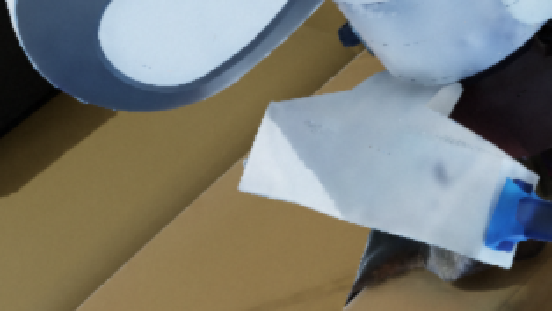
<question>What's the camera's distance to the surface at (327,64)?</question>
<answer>1639 mm</answer>
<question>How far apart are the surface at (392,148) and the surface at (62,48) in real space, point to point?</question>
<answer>124 mm</answer>
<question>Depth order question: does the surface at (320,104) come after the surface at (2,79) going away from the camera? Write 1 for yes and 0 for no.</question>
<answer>0</answer>
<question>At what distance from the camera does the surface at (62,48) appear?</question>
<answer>580 mm</answer>
